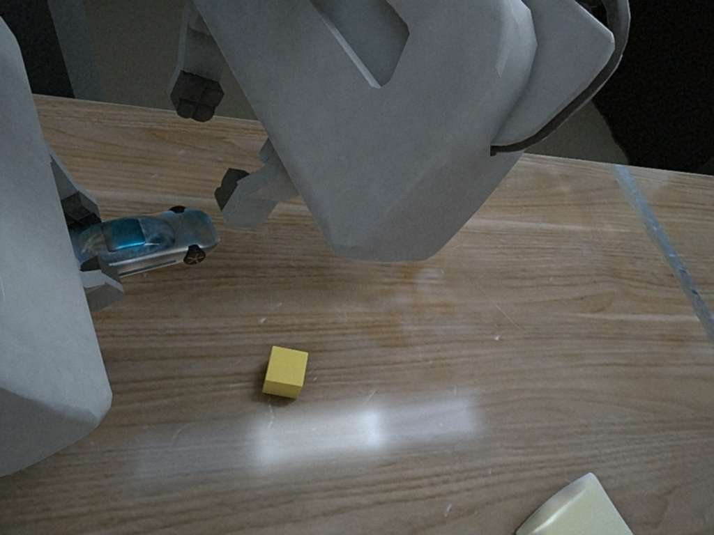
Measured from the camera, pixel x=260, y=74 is 148 mm away.
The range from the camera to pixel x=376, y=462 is 312 mm.
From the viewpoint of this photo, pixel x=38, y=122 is 192 mm away.
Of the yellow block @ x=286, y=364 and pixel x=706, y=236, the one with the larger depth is pixel x=706, y=236.
